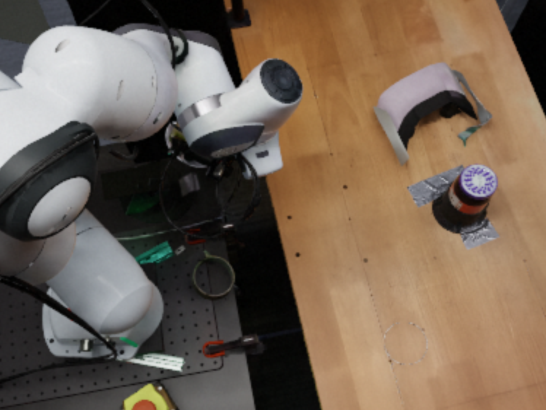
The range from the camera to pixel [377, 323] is 4.0 ft.
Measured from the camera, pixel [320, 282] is 4.1 ft away.
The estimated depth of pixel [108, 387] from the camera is 3.9 ft.
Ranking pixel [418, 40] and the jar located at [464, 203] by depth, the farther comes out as pixel [418, 40].
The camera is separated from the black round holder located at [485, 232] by 4.2 ft.
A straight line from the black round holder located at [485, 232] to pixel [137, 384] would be 2.4 ft long.
